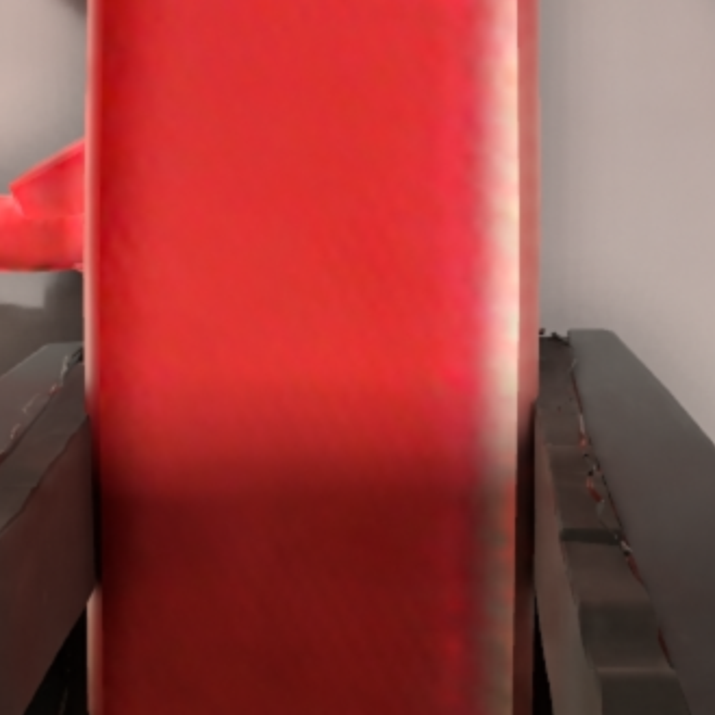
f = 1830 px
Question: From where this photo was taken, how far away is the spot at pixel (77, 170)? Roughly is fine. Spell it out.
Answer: Ten centimetres

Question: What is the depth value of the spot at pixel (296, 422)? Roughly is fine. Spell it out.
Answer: Nine centimetres

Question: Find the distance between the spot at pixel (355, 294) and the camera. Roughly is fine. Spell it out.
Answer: Nine centimetres

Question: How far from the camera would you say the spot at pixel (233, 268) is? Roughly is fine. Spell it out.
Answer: Nine centimetres

